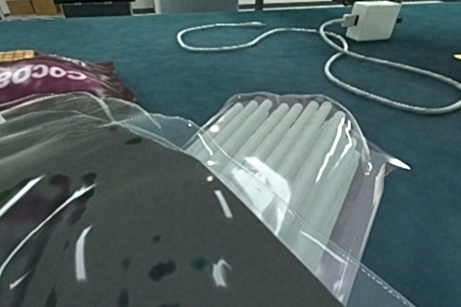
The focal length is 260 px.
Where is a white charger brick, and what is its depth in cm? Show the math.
Position in the image: (374, 15)
Edge pixels: (374, 1), (374, 39)
Apparent span = 39 - 1 = 38 px
Physical span ≈ 4.6 cm
Distance = focal length · physical span / apparent span = 260 · 4.6 / 38 = 31.5 cm
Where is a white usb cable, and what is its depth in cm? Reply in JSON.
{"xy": [332, 44], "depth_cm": 29.2}
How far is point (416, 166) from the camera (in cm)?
13.9
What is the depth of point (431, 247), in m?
0.100
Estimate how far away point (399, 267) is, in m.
0.094
